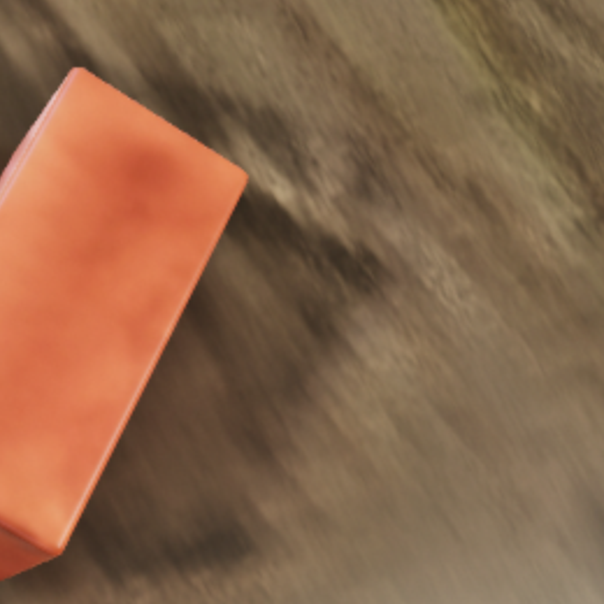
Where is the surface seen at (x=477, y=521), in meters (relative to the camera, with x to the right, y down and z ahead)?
(0.028, 0.035, 0.246)

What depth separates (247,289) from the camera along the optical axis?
0.785 feet

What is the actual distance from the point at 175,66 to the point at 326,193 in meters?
0.032

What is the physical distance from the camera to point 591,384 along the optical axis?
0.262 m

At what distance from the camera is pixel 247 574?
0.226 meters

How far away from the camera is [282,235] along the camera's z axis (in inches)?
9.63

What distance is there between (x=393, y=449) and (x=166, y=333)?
5.9 cm

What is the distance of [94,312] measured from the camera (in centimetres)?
19.3

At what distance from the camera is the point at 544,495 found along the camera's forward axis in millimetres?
252

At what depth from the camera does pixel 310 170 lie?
0.250 metres

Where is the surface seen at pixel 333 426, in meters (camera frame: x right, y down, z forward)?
(0.005, 0.020, 0.239)

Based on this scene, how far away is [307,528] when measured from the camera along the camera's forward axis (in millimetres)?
232

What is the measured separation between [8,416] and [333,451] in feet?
0.224

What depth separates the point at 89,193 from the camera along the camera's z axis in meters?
0.197

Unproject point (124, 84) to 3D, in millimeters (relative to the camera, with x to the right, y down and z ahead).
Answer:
(-28, -34, 240)
